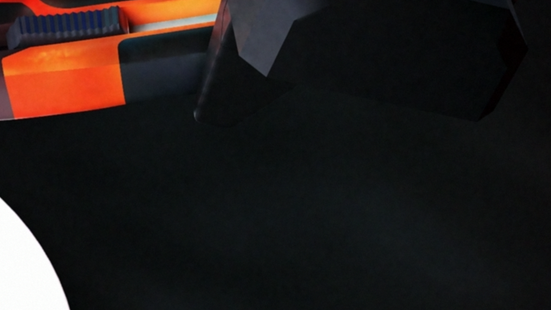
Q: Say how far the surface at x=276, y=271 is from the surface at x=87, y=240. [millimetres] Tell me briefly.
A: Around 56 millimetres.
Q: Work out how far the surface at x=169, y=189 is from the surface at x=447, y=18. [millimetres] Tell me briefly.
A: Best guess: 211 millimetres.
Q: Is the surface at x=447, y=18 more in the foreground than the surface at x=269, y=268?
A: Yes.
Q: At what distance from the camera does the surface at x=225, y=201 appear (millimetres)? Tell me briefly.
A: Depth: 690 millimetres.
